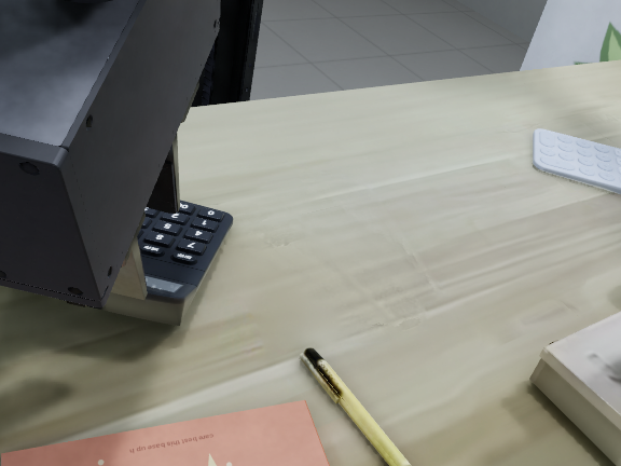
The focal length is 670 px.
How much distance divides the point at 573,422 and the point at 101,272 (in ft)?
1.02

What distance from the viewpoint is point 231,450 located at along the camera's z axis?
33.9 centimetres

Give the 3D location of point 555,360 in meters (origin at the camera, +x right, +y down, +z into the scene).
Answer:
(0.144, 0.075, 0.389)

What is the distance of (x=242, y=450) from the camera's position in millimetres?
340

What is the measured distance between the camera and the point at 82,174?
18.8cm

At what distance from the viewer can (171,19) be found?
0.788ft

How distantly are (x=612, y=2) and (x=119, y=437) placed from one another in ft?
3.33

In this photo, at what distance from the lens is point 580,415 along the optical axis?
40.0 cm

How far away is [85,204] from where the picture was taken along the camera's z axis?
0.643 ft

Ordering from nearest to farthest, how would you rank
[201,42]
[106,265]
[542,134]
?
[106,265] → [201,42] → [542,134]

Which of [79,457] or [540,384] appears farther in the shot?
[540,384]

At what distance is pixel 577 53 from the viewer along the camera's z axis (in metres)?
1.11

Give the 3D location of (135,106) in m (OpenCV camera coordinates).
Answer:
(-0.058, -0.042, 0.221)

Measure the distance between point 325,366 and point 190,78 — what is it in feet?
0.62

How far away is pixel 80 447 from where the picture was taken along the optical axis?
0.33 meters

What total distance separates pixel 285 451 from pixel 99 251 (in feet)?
0.57

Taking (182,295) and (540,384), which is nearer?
(182,295)

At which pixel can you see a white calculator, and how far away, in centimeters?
(568,155), 67.3 centimeters
